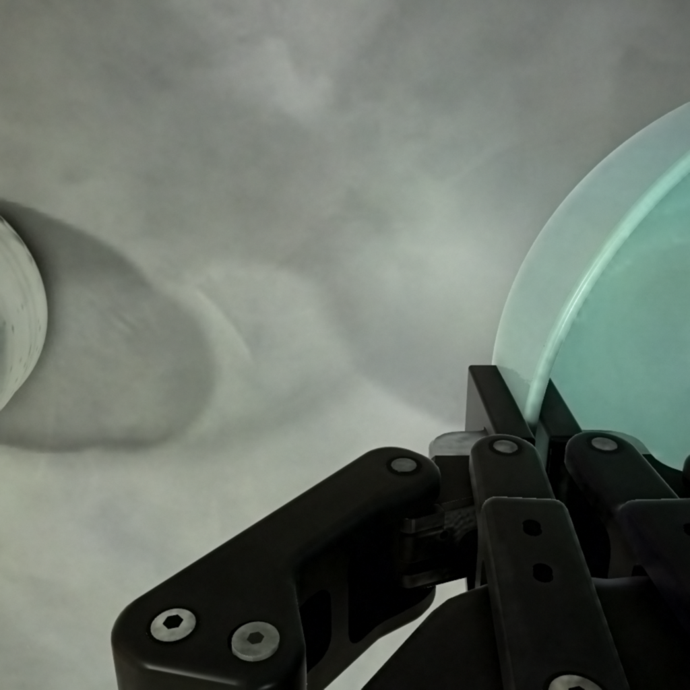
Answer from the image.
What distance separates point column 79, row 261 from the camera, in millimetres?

I'd estimate 229 millimetres.

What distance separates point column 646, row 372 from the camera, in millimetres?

I'd estimate 222 millimetres.

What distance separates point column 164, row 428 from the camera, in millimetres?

I'd estimate 251 millimetres.

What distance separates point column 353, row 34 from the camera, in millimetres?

I'd estimate 217 millimetres.

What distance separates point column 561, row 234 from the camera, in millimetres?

I'd estimate 151 millimetres.

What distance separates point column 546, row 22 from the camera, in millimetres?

I'd estimate 223 millimetres.

